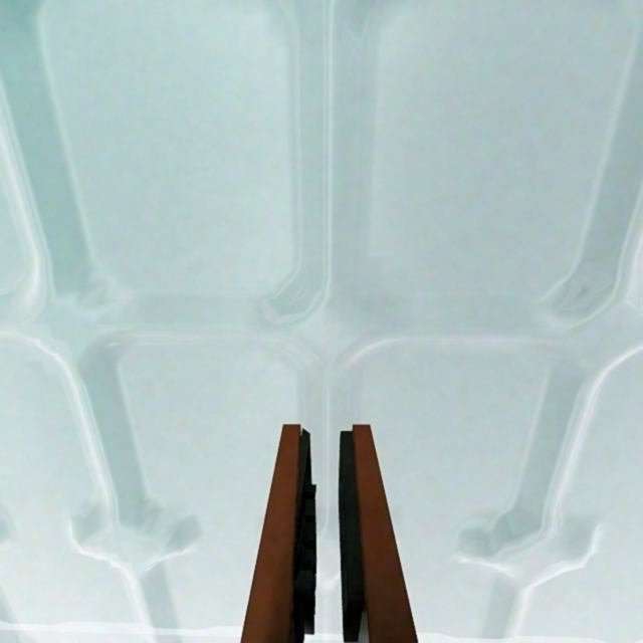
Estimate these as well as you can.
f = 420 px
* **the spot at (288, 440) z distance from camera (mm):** 97
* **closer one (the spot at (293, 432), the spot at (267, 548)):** spot at (267, 548)
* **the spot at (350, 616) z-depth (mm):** 78
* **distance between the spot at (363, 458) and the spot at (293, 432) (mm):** 17
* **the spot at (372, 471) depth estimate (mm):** 90
